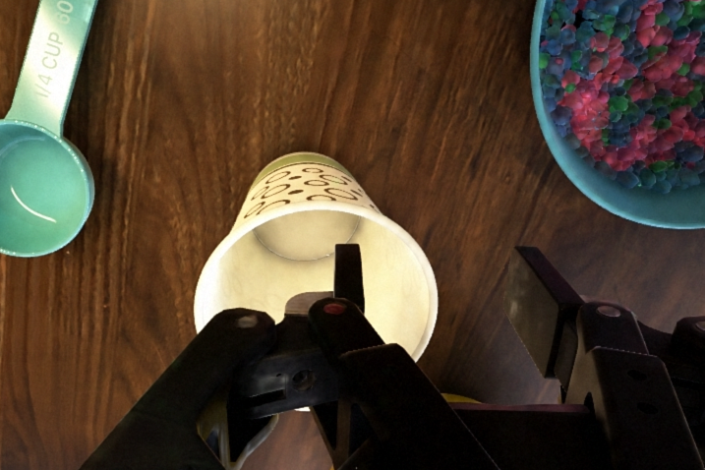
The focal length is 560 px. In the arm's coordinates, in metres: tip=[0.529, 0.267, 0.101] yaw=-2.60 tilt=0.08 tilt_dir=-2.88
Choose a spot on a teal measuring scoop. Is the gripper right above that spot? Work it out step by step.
Teal measuring scoop: at (20, 188)
Where the gripper would land: (412, 239)
Offset right in the picture ≈ -0.176 m
Offset up in the picture ≈ -0.017 m (measured in the arm's xy plane; from this camera angle, the point appears above the landing spot)
Picture right, in the arm's axes = (cos(yaw), sin(yaw)) = (cos(-2.60), sin(-2.60)) = (-0.857, -0.516)
Picture up, in the arm's axes = (-sin(yaw), cos(yaw)) = (0.516, -0.857)
Move = offset right * picture right + offset up * picture up = -0.176 * (-0.857, -0.516) + (-0.017) * (0.516, -0.857) = (0.142, 0.105) m
Goal = tip + move = (0.529, 0.267) + (0.142, 0.105) = (0.671, 0.372) m
Distance to move = sqrt(0.142^2 + 0.105^2) = 0.177 m
Lined up (within 0.02 m)? 0.177 >= 0.02, so no
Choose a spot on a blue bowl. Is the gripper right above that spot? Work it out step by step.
Blue bowl: at (593, 183)
Where the gripper would land: (412, 239)
Offset right in the picture ≈ 0.095 m
Offset up in the picture ≈ 0.000 m
Picture right, in the arm's axes = (cos(yaw), sin(yaw)) = (cos(-2.60), sin(-2.60)) = (-0.857, -0.516)
Picture up, in the arm's axes = (-sin(yaw), cos(yaw)) = (0.516, -0.857)
Move = offset right * picture right + offset up * picture up = 0.095 * (-0.857, -0.516) + 0.000 * (0.516, -0.857) = (-0.081, -0.049) m
Goal = tip + move = (0.529, 0.267) + (-0.081, -0.049) = (0.448, 0.218) m
Distance to move = sqrt((-0.081)^2 + (-0.049)^2) = 0.095 m
Lined up (within 0.02 m)? 0.095 >= 0.02, so no
